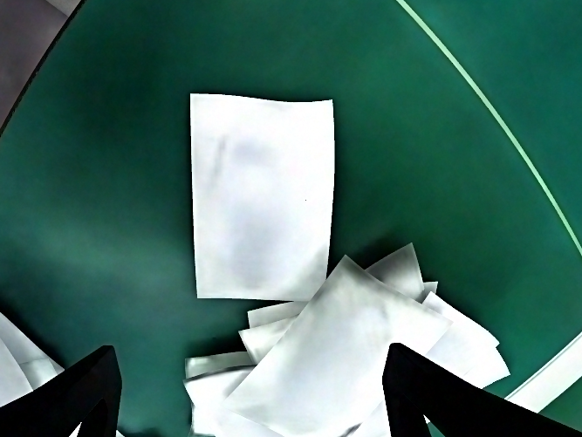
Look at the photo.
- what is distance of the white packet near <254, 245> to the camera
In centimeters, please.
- approximately 17.4 cm
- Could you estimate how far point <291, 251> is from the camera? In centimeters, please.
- approximately 17.6 cm
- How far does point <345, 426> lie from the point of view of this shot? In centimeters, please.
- approximately 17.4 cm
